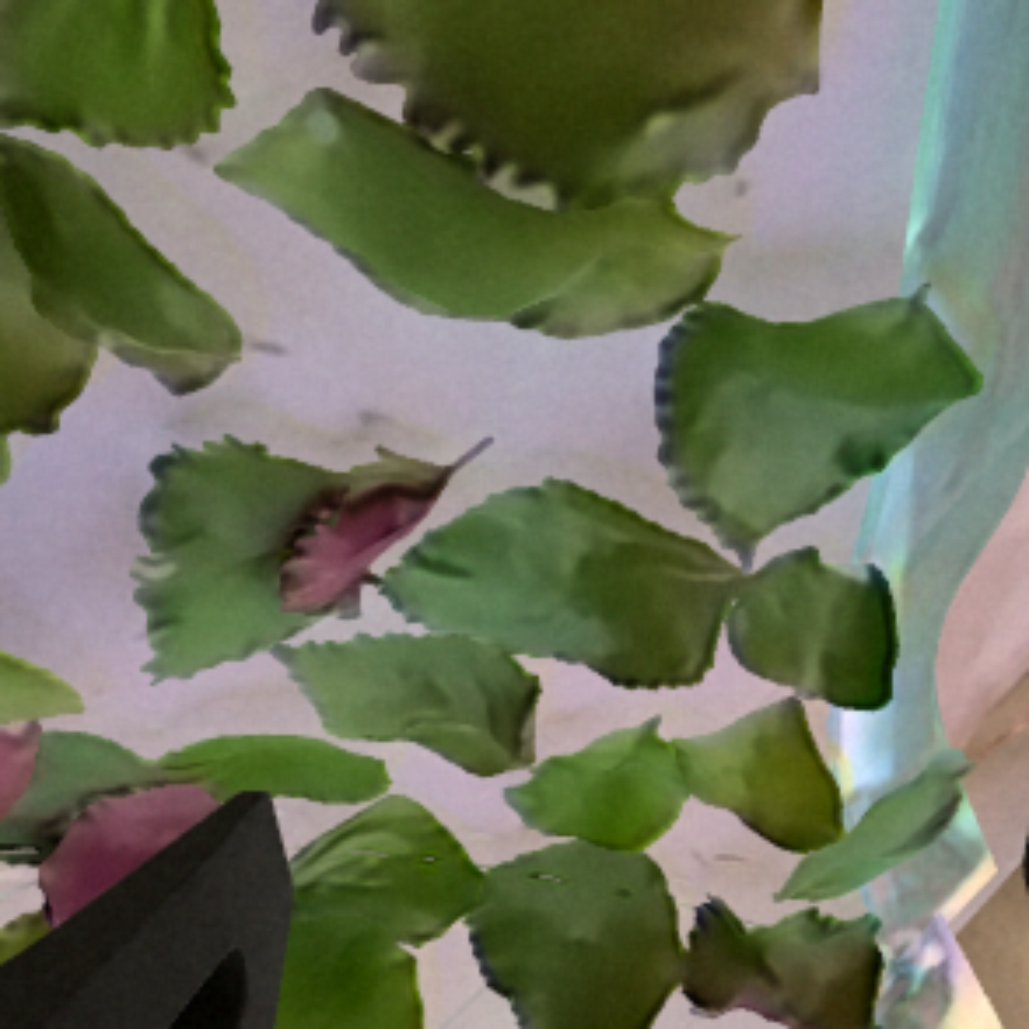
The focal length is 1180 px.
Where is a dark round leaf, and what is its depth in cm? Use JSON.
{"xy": [607, 946], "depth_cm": 41.3}
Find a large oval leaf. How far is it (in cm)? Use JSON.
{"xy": [631, 596], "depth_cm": 29.0}
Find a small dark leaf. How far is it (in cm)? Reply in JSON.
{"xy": [827, 645], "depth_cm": 29.2}
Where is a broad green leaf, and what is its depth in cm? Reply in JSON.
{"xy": [820, 414], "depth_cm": 23.0}
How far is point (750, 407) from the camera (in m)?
0.239
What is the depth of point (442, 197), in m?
0.178
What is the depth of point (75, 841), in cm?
34.8
